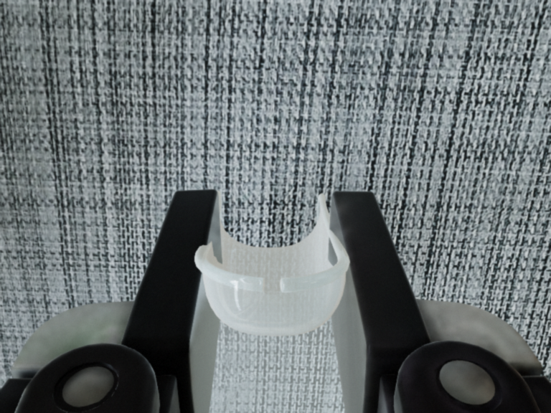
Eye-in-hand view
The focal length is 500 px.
Please tell me the depth of the point at 91,220 as seen from the camera. Use cm. Just the number.
16
Figure out whether the point at 106,303 or the point at 13,43 is nearer the camera.
point at 106,303
Please tell me the depth of the point at 333,73 as seen from the camera. Use cm. Just the number.
15
At what distance from the camera does the point at 516,214 appear (cm)? Just the number.
16
